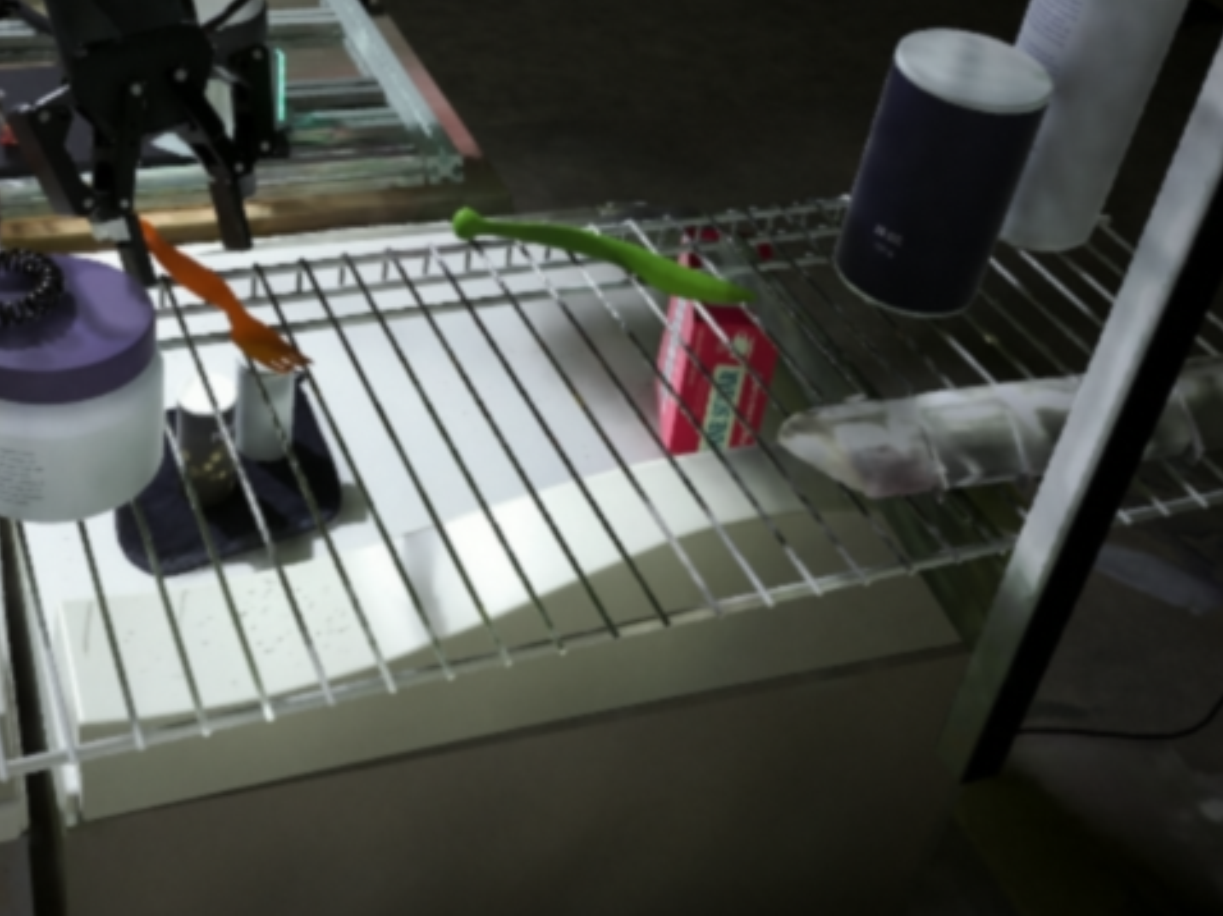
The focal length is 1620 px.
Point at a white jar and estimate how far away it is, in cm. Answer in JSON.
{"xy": [60, 461], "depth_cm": 67.3}
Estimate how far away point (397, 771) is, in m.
1.027
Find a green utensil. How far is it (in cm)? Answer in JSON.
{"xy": [615, 252], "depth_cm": 90.6}
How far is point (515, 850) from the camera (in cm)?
112.4
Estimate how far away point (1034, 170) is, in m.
0.954
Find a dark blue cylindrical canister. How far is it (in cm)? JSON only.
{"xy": [965, 83], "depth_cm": 84.5}
